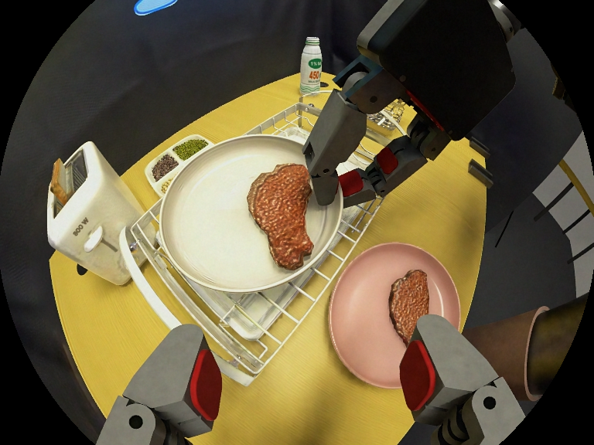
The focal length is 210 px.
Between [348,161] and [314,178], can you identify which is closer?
[314,178]

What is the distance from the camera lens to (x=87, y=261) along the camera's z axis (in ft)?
0.588

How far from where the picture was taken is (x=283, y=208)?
0.230m

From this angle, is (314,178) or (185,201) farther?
(185,201)

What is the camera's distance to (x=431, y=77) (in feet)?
0.333

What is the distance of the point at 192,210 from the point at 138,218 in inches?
4.31

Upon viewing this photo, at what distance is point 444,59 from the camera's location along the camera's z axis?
8.6cm

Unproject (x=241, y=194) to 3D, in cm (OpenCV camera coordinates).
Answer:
(-7.0, -3.6, 25.3)

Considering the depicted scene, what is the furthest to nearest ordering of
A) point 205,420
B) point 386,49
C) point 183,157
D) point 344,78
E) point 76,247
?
point 183,157
point 76,247
point 344,78
point 386,49
point 205,420

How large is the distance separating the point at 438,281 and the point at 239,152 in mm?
370

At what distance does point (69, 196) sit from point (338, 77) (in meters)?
0.359

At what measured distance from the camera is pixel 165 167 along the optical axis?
391 mm

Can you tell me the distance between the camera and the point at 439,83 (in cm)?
10.5

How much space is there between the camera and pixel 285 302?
249 mm

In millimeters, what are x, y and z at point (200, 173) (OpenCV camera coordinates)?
(-134, -69, 262)

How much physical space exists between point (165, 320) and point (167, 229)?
0.110 meters

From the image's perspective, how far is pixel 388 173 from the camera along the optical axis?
202 mm
